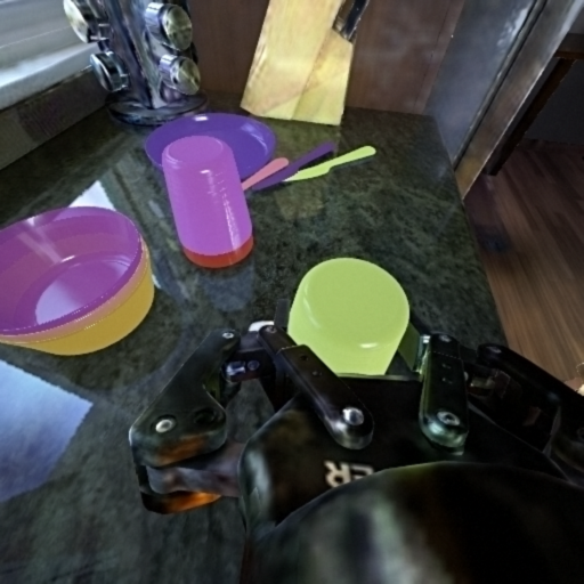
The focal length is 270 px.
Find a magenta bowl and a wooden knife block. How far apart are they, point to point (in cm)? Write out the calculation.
Magenta bowl: pixel (59, 272), depth ≈ 24.3 cm
Wooden knife block: pixel (308, 40), depth ≈ 39.7 cm
Gap in the image plane ≈ 42.2 cm
Depth gap = 39.7 − 24.3 = 15.4 cm
Straight-line distance = √(gap in the image plane² + depth gap²) = √(42.2² + 15.4²) = 44.9 cm
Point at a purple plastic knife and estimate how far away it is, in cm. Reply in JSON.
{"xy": [270, 181], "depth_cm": 36.4}
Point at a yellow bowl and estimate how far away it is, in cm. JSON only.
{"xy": [74, 323], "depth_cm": 17.2}
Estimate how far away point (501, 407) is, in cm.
11.4
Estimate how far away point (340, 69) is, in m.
0.418
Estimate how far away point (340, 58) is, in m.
0.408
